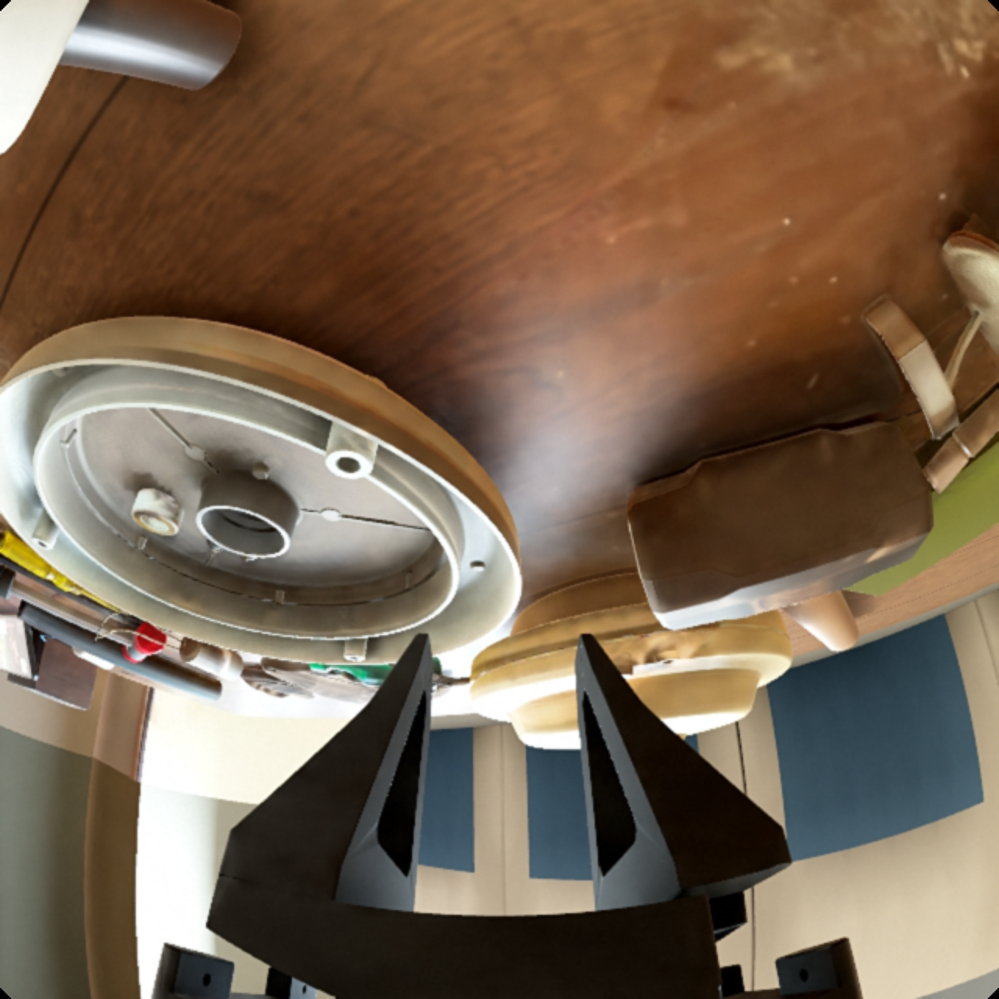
**In the left-right direction, how far is the small bushing near (x=170, y=514) from the fingers?**
12.6 cm to the left, approximately.

**The gripper needs to line up with the spot at pixel (x=882, y=501); what side-to-side move does that take?**
Close to 11.4 cm to the right.

**For alignment with the spot at pixel (x=695, y=693), would you move the gripper left or right?**
Right!

**The gripper needs to line up with the spot at pixel (x=511, y=689); what side-to-side move does that take?**
It's 0.4 cm to the right.

